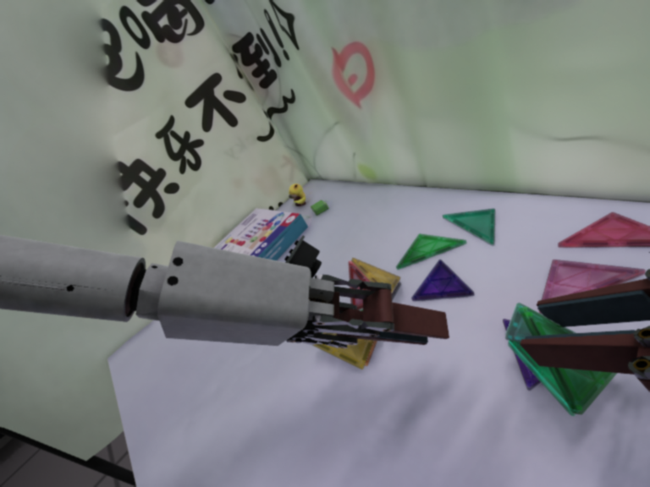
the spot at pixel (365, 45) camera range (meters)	0.493
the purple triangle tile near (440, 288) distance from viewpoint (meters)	0.385
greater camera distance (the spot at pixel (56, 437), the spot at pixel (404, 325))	spot at pixel (56, 437)
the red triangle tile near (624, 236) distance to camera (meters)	0.331
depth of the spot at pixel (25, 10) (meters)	0.455
